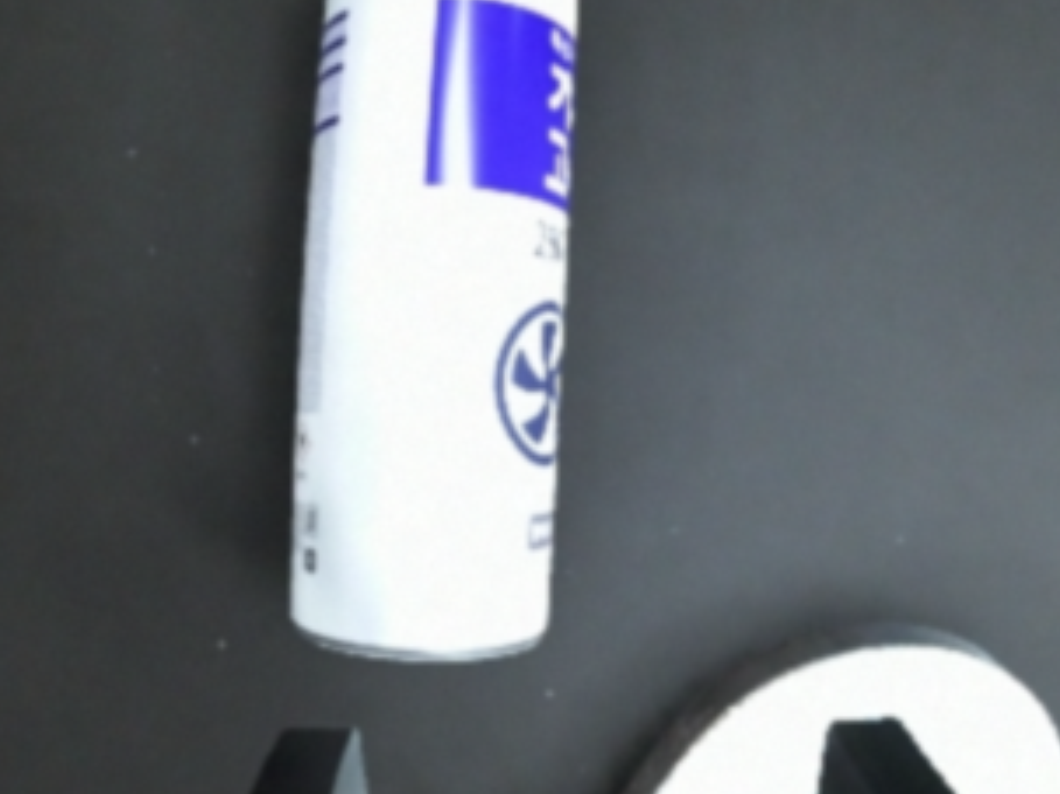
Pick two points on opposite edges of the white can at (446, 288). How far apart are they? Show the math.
Real span ≈ 5.6 cm
Endpoints: (305, 281), (562, 294)
Span in pixels = √((562 - 305)² + (294 - 281)²) = 257 px
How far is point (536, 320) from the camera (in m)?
0.205
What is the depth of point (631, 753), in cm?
26.9
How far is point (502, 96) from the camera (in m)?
0.193
